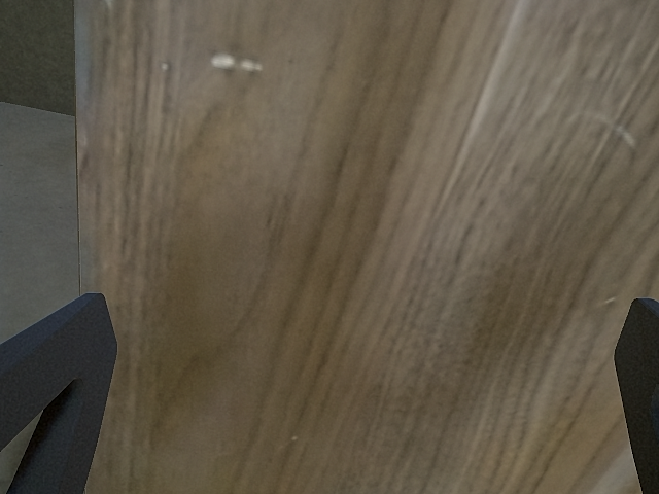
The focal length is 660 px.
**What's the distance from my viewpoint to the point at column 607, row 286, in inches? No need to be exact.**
8 in

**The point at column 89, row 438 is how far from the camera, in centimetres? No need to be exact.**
11 cm

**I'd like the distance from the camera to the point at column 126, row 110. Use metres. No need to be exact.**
0.19 m

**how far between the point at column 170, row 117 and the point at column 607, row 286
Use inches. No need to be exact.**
6 in

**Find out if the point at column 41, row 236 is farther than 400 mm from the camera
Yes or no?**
Yes

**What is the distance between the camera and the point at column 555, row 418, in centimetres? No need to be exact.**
25 cm

